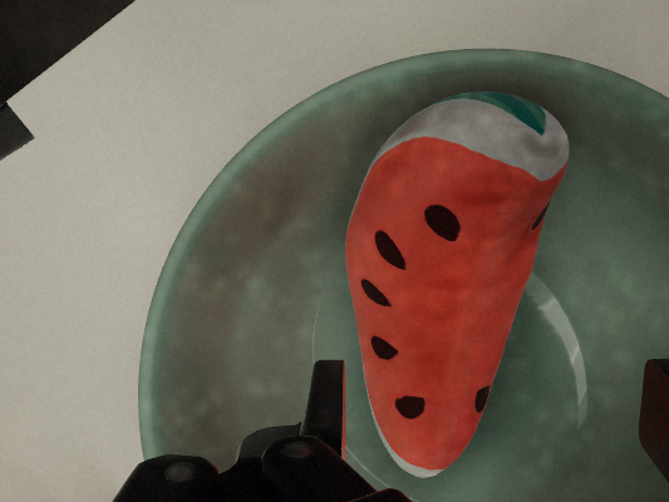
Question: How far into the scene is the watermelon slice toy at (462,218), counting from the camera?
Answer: 16.2 cm.

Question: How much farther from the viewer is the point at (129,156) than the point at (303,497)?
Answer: 16.3 cm.

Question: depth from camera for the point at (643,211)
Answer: 19.8 cm.

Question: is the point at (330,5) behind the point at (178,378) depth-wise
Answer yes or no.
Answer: Yes.

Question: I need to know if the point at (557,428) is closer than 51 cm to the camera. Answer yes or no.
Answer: Yes.

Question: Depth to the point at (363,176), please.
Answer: 21.2 cm.

